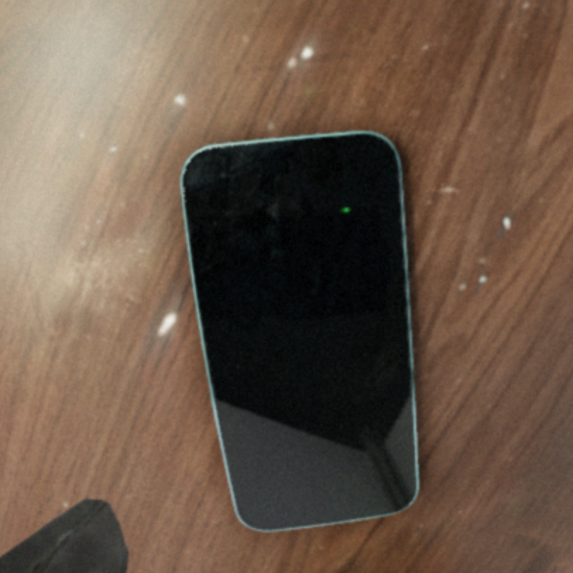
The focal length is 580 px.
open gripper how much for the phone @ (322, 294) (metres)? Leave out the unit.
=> 0.070
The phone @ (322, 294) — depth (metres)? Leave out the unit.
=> 0.186
